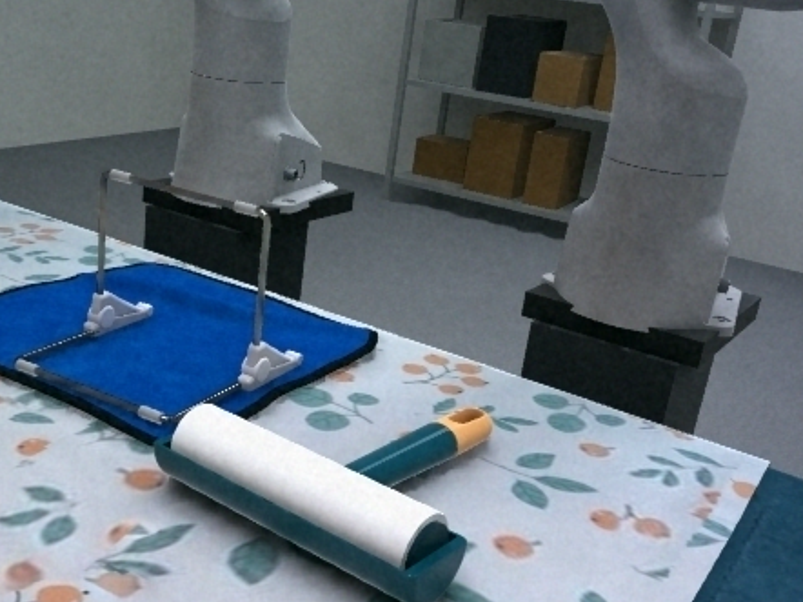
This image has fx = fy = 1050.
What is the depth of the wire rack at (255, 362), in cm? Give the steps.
True size: about 16.0 cm
Edge pixels: (137, 412), (220, 198)
Size in the image = sqrt((220 - 137)^2 + (412 - 198)^2) = 230 px
Distance from the camera = focal length * true size / size in the image = 1050 * 16.0 / 230 = 73.0 cm
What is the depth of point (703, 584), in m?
0.589
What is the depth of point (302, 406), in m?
0.752
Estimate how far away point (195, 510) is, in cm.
60.1
